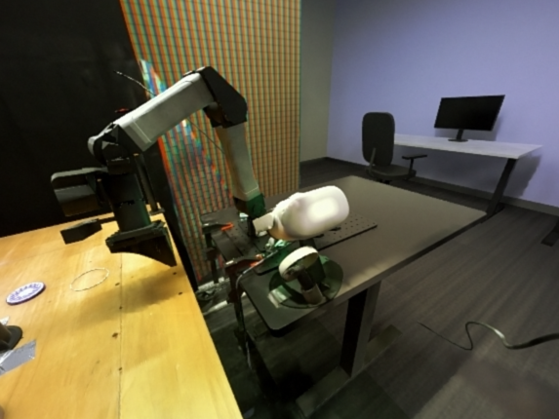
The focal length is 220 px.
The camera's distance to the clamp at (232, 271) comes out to 545mm.
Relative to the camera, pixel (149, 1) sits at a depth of 976mm.
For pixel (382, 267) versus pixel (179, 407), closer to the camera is pixel (179, 407).
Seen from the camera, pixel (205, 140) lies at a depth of 1292mm.
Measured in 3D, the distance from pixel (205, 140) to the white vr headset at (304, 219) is 1082mm.
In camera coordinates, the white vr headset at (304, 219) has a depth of 419mm.
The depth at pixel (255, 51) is 1273mm.
